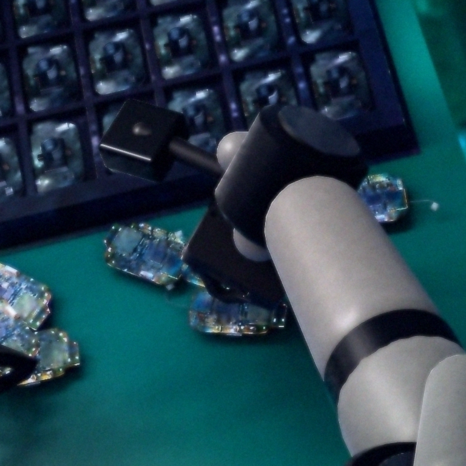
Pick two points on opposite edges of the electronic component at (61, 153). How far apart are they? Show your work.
Actual span ≈ 3.6 cm
Edge pixels: (31, 158), (81, 150)
Span in the image = √((81 - 31)² + (158 - 150)²) = 51 px
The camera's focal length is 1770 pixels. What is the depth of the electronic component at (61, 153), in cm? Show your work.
Depth = focal length × actual span / span in the image = 1770 × 3.6 / 51 = 124.9 cm
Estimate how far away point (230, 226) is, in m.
1.061
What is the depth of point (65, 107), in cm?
130.0
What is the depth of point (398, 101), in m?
1.296
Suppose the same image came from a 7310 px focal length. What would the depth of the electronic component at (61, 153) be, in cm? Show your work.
Depth = focal length × actual span / span in the image = 7310 × 3.6 / 51 = 516.0 cm
